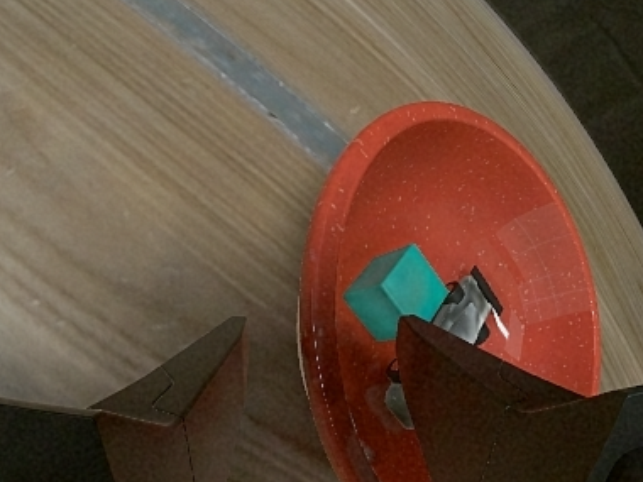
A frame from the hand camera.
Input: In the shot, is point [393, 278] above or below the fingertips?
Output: above
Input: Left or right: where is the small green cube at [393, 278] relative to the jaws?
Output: right
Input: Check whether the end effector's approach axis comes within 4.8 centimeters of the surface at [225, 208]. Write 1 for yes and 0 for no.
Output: 1
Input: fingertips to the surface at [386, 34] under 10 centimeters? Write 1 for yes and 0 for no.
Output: 0
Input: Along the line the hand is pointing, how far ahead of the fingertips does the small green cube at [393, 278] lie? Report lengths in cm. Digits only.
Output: 4.3
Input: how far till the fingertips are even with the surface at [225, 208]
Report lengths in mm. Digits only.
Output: 59
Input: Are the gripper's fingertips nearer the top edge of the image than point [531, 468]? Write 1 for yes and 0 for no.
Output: 1
